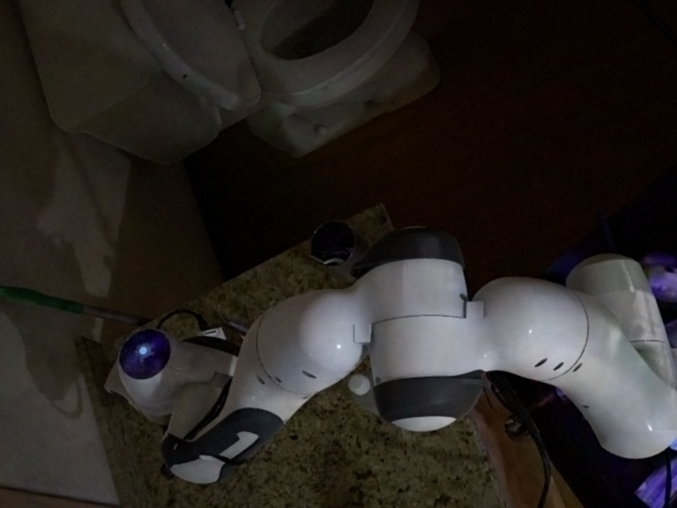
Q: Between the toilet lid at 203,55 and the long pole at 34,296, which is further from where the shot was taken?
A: toilet lid
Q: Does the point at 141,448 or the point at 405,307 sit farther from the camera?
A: point at 141,448
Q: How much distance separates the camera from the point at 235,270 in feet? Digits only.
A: 9.8
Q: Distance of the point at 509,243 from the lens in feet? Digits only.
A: 9.0
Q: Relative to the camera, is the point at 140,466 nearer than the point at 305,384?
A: No
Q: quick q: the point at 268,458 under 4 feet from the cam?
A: No
